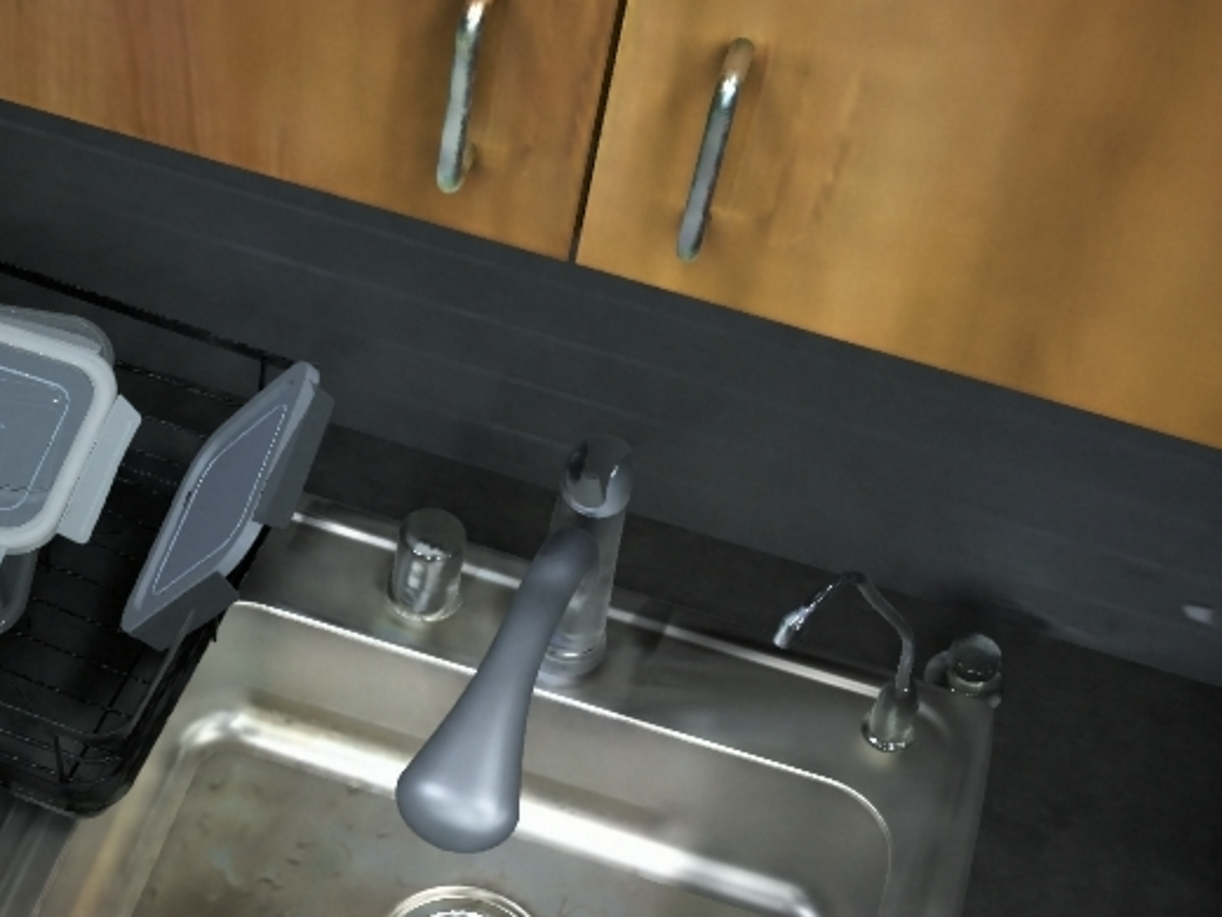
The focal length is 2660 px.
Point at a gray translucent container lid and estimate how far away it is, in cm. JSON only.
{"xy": [205, 541], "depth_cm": 155.0}
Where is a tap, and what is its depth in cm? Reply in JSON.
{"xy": [588, 487], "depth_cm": 145.2}
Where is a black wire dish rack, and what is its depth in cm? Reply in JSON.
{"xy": [102, 739], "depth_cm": 146.1}
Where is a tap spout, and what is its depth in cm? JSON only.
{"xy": [480, 730], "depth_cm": 140.2}
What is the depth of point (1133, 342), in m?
1.141
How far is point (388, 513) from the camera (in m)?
1.750
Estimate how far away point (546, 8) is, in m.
1.102
